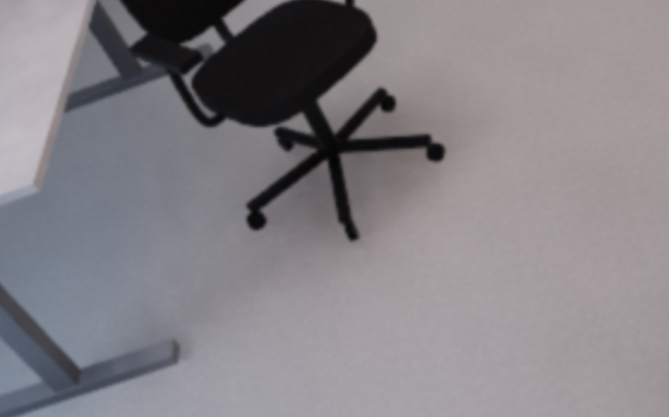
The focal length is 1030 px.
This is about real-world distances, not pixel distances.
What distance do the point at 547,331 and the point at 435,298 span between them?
358 millimetres

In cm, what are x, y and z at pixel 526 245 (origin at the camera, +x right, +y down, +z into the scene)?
(51.0, 9.8, 271.9)

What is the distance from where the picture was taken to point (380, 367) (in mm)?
2617

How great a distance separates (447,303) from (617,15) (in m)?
1.249

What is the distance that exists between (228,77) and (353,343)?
841 mm

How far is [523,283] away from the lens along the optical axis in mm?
2621

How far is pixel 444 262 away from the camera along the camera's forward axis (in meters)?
2.801

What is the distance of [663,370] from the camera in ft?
7.376

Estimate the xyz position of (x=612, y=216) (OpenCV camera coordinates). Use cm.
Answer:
(73.1, 2.0, 266.3)

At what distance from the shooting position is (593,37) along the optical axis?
3282 millimetres

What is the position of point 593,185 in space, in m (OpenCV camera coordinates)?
(0.708, -0.064, 2.780)

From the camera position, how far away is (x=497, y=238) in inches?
109.62

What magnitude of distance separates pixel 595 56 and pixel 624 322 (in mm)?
1112

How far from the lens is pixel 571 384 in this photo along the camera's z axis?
2327 millimetres

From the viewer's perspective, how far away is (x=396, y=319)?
2717mm

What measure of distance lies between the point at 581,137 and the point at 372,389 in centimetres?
97.6

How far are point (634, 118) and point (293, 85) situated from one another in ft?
3.187

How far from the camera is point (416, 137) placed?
309.7 cm
